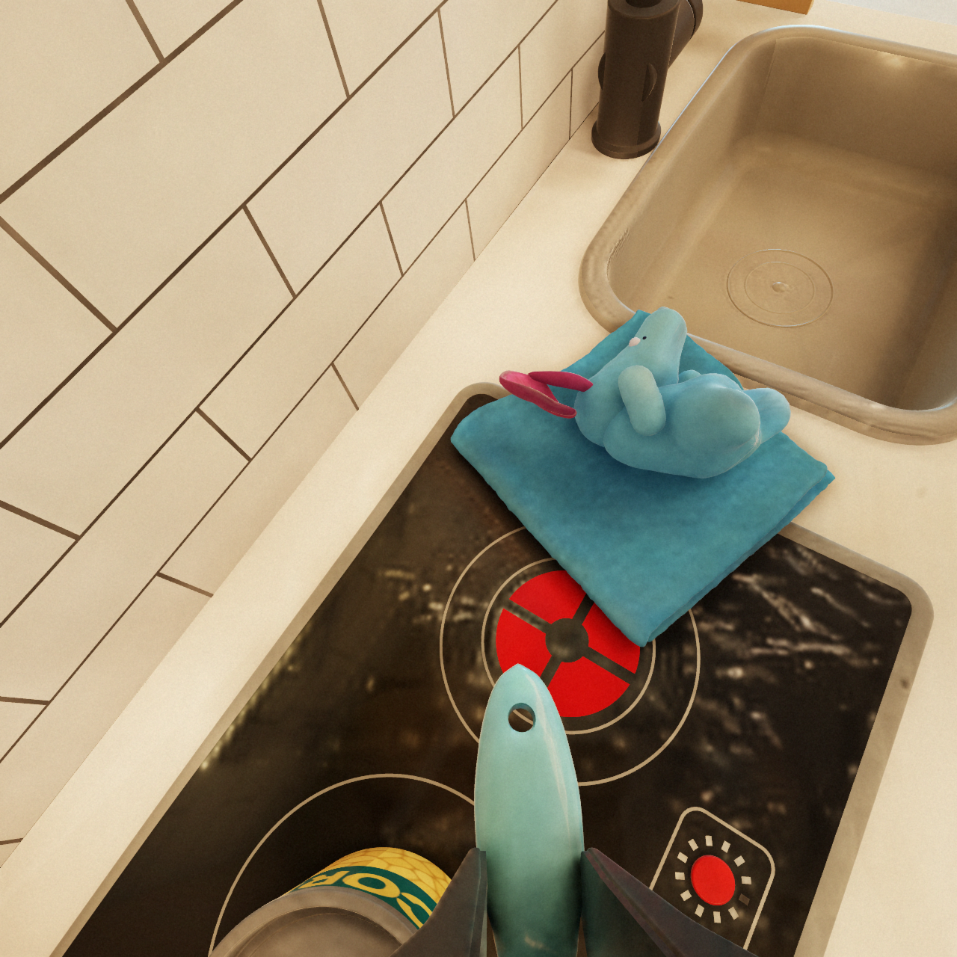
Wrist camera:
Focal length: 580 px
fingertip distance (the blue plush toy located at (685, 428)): 0.13 m
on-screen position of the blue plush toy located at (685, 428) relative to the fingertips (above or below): above
